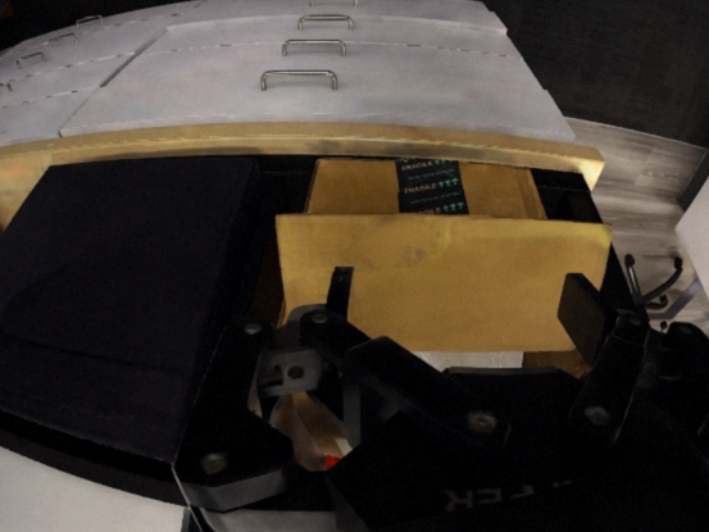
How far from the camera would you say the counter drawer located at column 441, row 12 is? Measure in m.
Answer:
0.788 meters
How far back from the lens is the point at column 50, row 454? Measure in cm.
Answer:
25.4 centimeters
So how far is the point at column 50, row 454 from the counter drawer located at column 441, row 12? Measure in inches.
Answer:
39.6 inches
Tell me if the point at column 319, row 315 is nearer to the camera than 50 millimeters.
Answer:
No
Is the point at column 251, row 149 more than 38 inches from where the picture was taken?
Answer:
No
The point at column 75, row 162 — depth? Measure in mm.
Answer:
506 millimeters
